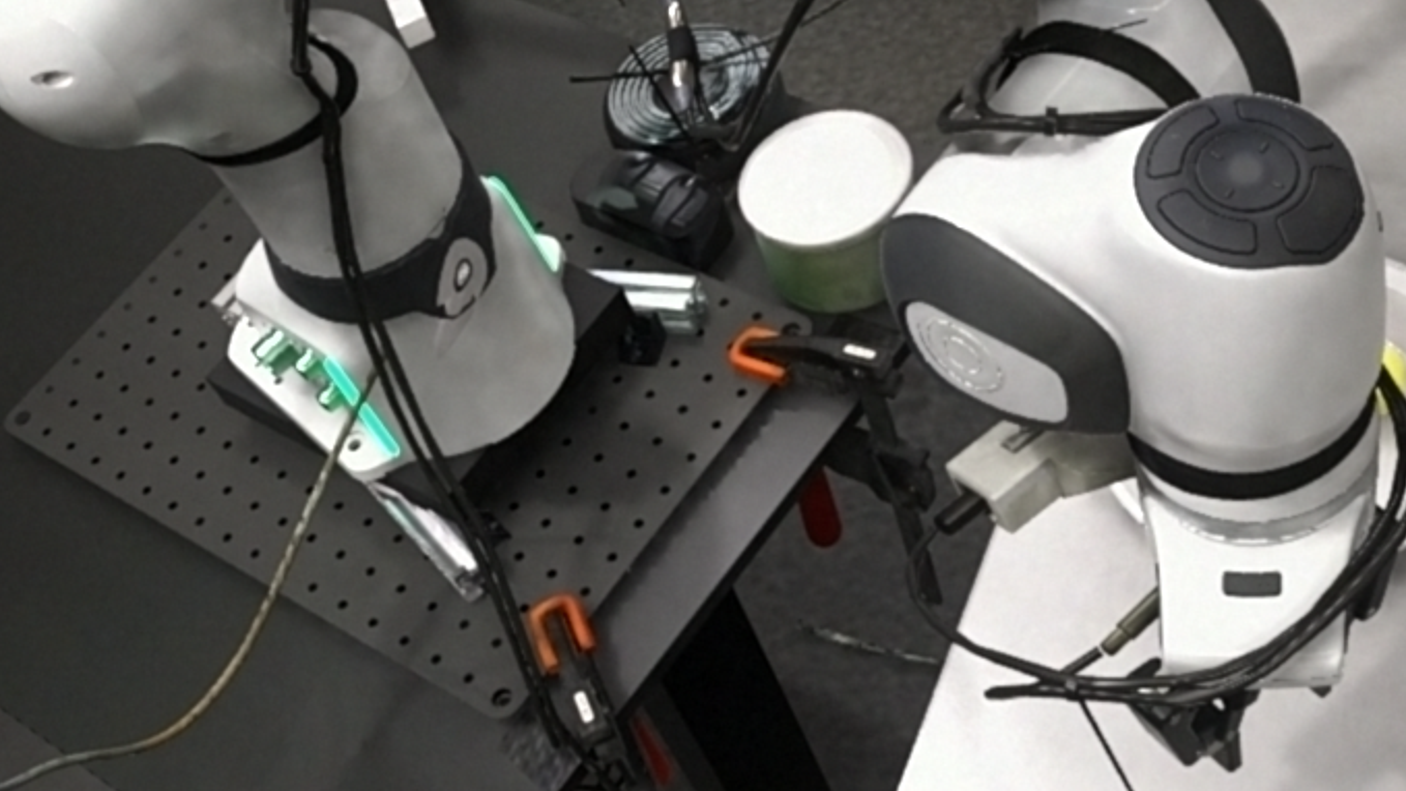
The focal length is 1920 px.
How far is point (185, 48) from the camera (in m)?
0.808
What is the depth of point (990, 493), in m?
0.761
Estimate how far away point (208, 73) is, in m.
0.826
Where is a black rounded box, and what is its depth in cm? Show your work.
Position in the image: (653, 193)
Endpoints: (575, 172), (732, 236)
Span in pixels = √((732 - 575)² + (236 - 172)²) = 170 px
True span ≈ 11.0 cm
Depth = focal length × true span / span in pixels = 1920 × 11.0 / 170 = 124.2 cm
